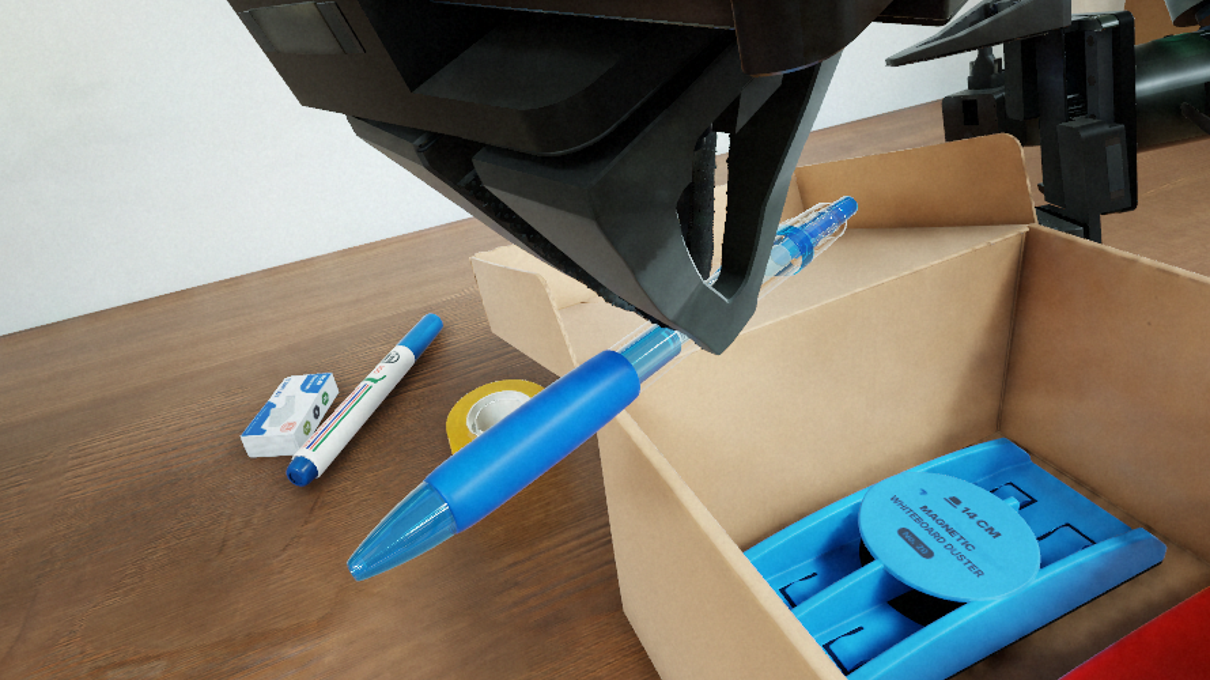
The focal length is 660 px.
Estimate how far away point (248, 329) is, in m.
0.477
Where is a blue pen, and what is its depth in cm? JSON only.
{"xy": [465, 498], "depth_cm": 10.0}
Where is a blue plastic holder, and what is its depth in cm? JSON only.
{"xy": [876, 597], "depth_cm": 22.0}
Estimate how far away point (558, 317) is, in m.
0.201
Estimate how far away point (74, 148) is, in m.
0.492
